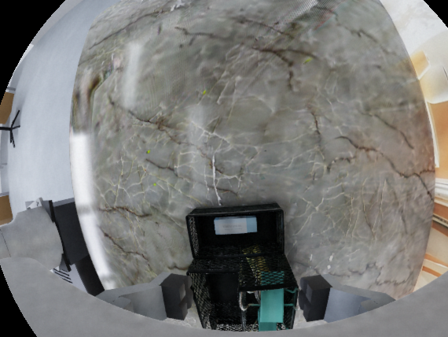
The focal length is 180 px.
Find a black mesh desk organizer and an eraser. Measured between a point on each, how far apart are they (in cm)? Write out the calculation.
Black mesh desk organizer: at (227, 278), depth: about 22.4 cm
Eraser: at (240, 221), depth: about 20.4 cm
Gap across the image: about 9.0 cm
Depth gap = 22.4 - 20.4 = 2.0 cm
Distance = sqrt(gap across the image^2 + depth gap^2) = sqrt(9.0^2 + 2.0^2) = 9.2 cm
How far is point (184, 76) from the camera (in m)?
0.197
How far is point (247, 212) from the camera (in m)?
0.173
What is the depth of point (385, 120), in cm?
20.0
